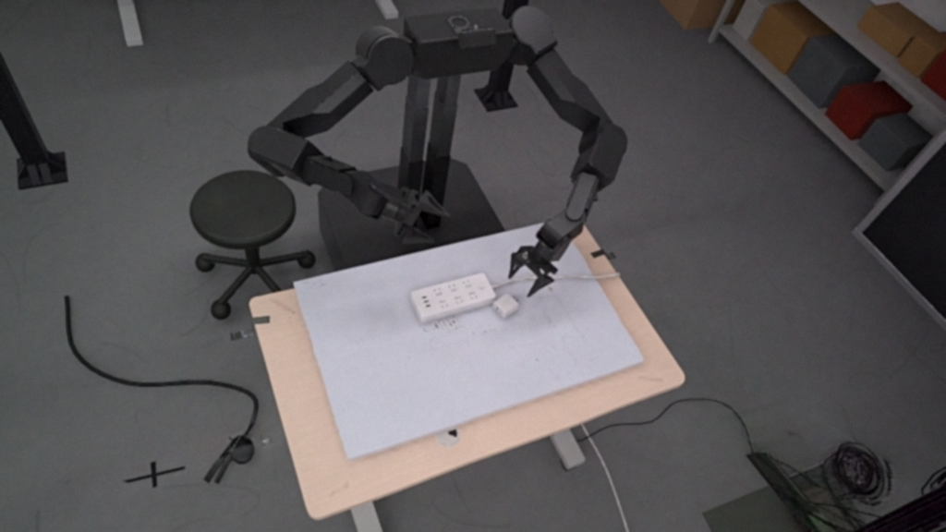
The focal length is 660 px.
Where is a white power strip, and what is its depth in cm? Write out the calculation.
Pixel: (468, 298)
Opposite edges: (413, 308), (494, 285)
Size in the image = √((494 - 413)² + (308 - 285)²) = 84 px
True size ≈ 23.3 cm
Depth = focal length · true size / size in the image = 660 · 23.3 / 84 = 183.1 cm
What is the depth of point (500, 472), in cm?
213.3
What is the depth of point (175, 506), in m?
1.93
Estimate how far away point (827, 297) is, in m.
2.82
